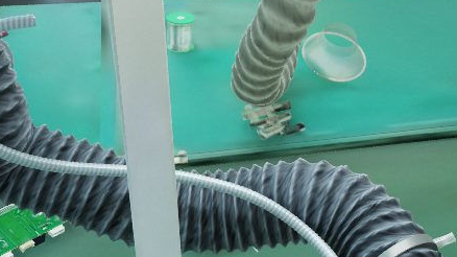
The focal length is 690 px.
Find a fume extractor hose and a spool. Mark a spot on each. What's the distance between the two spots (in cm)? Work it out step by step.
Fume extractor hose: at (312, 213), depth ≈ 62.9 cm
Spool: at (177, 44), depth ≈ 138.0 cm
Gap across the image ≈ 25.9 cm
Depth gap = 138.0 − 62.9 = 75.1 cm
Total distance = √(gap across the image² + depth gap²) = √(25.9² + 75.1²) = 79.4 cm
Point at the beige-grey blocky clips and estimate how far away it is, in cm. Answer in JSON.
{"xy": [253, 115], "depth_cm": 112.0}
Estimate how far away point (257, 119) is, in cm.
111.1
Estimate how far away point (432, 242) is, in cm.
60.4
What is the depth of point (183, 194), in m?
0.652
